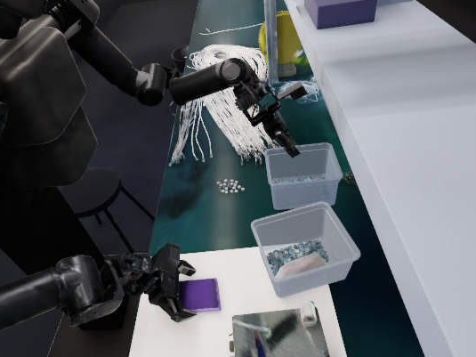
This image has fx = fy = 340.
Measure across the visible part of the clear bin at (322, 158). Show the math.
Physical span ≈ 20.2 cm
Edge pixels: (267, 180), (341, 172)
Span in pixels = √((341 − 267)² + (180 − 172)²) = 74 px
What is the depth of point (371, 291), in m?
0.803
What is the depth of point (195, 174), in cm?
120.4
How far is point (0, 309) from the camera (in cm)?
57.4
